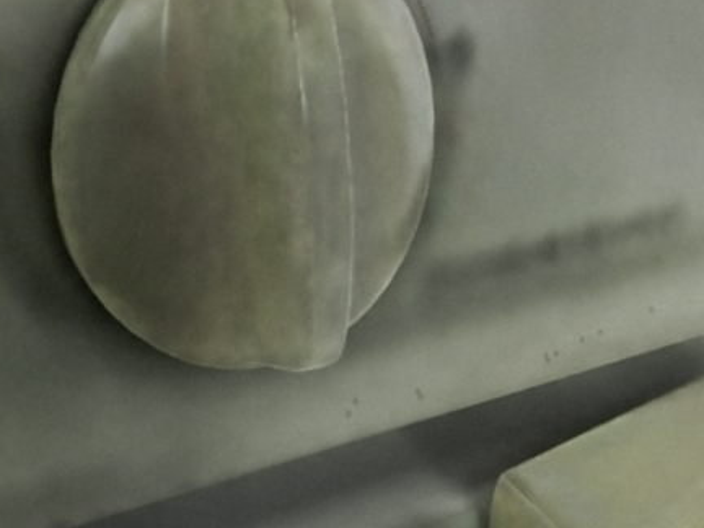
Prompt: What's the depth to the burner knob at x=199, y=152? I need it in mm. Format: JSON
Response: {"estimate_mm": 230}

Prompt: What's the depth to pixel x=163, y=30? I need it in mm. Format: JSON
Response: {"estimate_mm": 226}

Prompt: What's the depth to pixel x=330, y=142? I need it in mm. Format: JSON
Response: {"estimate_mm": 218}

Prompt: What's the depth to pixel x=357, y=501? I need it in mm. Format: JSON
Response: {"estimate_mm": 292}

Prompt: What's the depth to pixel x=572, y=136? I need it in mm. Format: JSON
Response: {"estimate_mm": 271}

